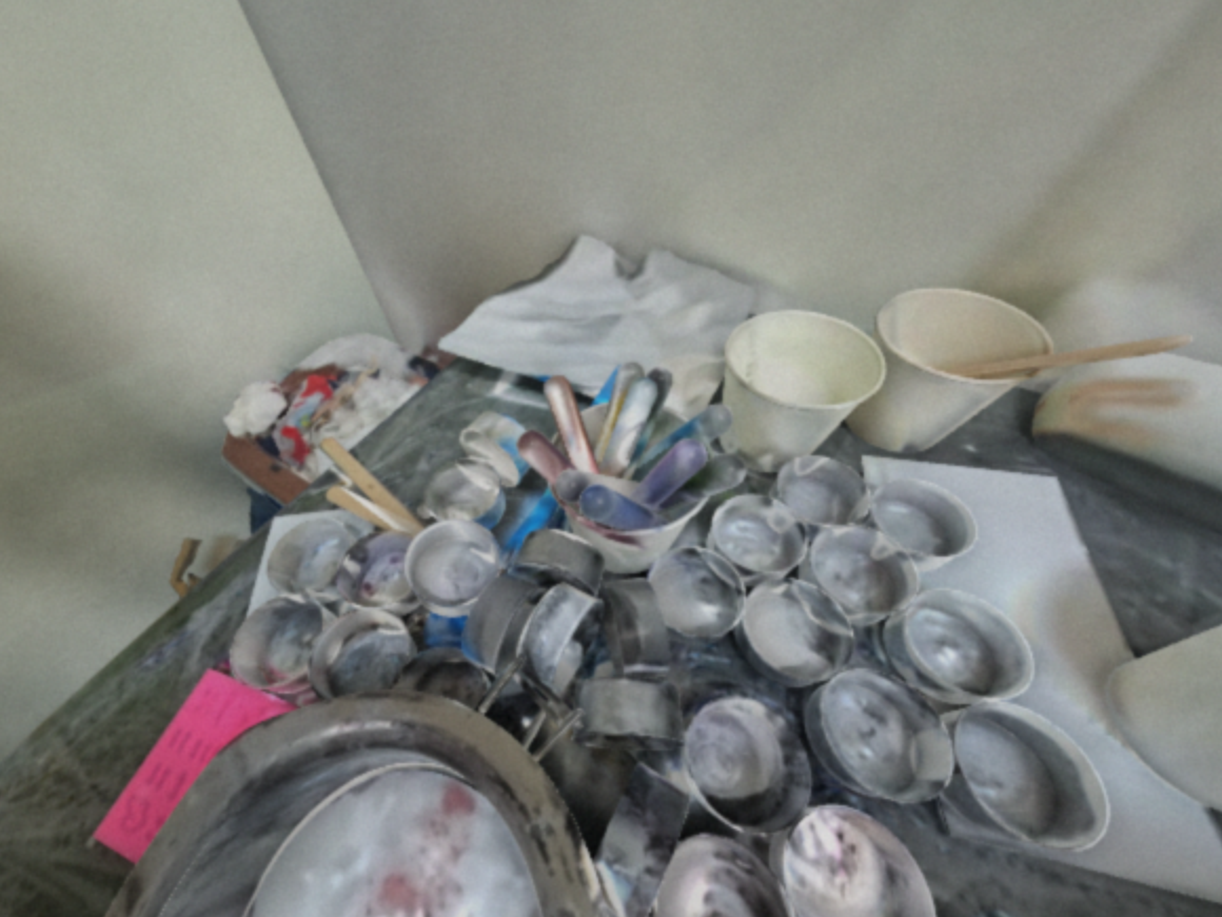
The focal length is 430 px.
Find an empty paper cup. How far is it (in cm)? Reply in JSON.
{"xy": [774, 410], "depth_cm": 19.8}
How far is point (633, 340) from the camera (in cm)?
31.2
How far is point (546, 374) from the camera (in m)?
0.27
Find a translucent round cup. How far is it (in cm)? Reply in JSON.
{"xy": [949, 665], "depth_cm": 17.9}
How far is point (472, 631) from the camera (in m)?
0.17
